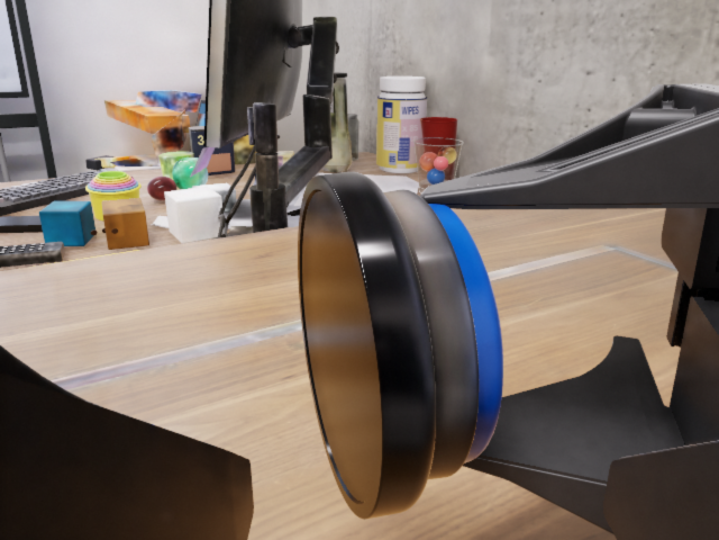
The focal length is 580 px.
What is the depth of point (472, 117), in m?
1.205
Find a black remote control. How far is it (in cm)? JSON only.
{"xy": [39, 255], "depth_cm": 76.4}
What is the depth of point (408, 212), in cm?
13.7
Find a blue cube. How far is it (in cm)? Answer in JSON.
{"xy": [79, 224], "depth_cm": 82.0}
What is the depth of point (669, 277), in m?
0.592
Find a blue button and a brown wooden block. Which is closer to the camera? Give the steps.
Blue button: at (407, 349), depth ≈ 11.4 cm
Brown wooden block: at (130, 215), depth ≈ 81.4 cm
Compare the depths: 11.4 < 81.4
Answer: blue button
